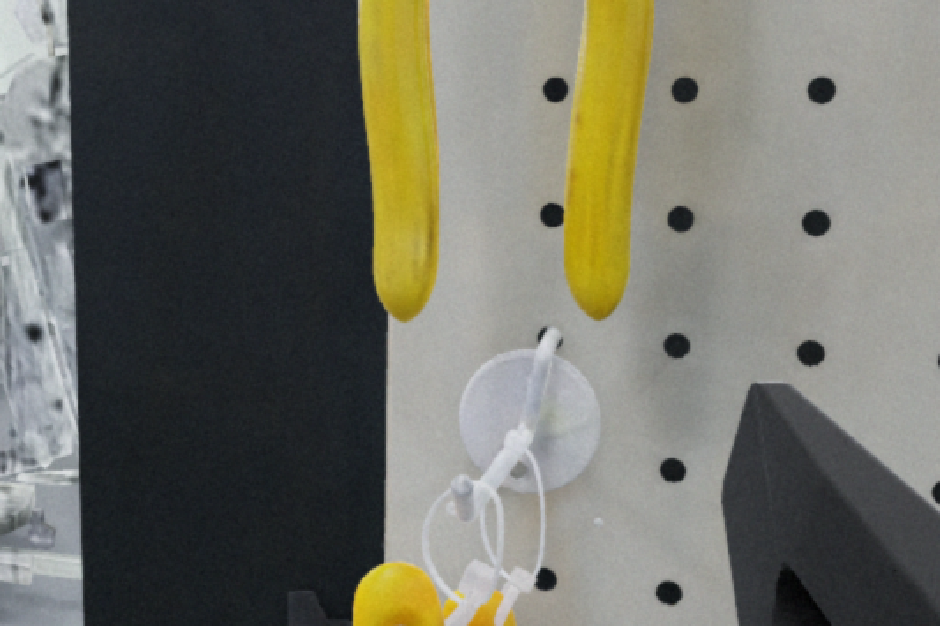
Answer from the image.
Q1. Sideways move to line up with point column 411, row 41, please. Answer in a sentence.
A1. For the fingers to line up with point column 411, row 41, the hand should shift 23 mm to the right.

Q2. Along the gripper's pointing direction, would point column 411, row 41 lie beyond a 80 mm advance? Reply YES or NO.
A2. YES

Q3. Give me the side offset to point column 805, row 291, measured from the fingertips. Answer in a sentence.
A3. Laterally, point column 805, row 291 lies away from the gripper tips by 116 mm to the right.

